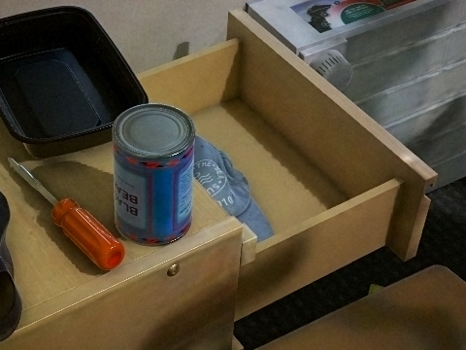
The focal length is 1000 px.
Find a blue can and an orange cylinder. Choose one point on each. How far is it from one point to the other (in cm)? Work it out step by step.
Blue can: at (167, 134), depth ≈ 88.7 cm
Orange cylinder: at (80, 230), depth ≈ 91.5 cm
Gap in the image plane ≈ 11.9 cm
Depth gap = 91.5 - 88.7 = 2.8 cm
Total distance = √(gap in the image plane² + depth gap²) = √(11.9² + 2.8²) = 12.2 cm
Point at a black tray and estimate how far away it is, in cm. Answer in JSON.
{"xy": [47, 109], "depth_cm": 107.7}
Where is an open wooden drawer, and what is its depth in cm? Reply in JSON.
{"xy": [246, 247], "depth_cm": 98.5}
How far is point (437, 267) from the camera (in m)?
0.975
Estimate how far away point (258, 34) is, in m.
1.305
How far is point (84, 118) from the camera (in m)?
1.068
